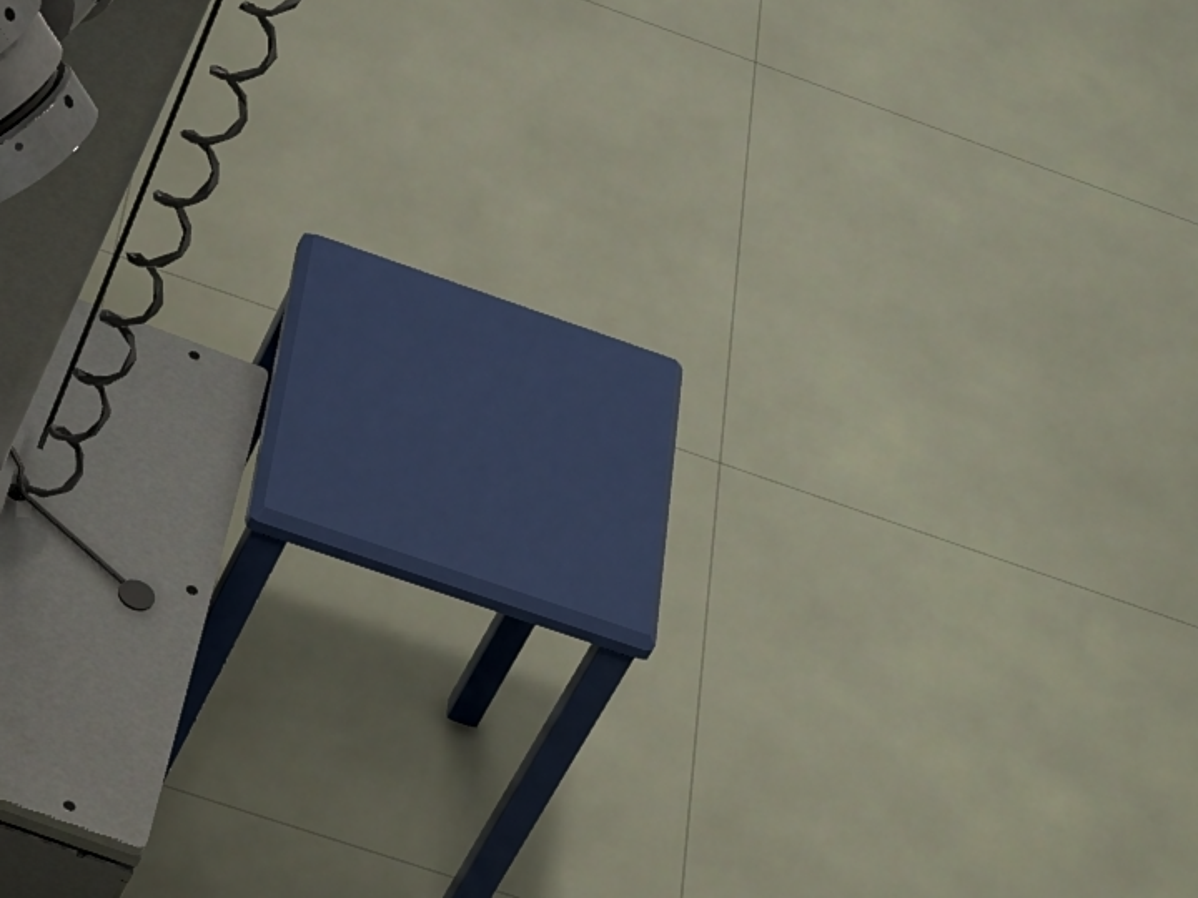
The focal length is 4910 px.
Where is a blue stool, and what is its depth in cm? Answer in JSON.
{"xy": [516, 424], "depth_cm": 386.0}
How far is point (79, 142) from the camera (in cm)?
269.1
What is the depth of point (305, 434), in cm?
375.5
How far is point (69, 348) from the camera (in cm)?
377.5
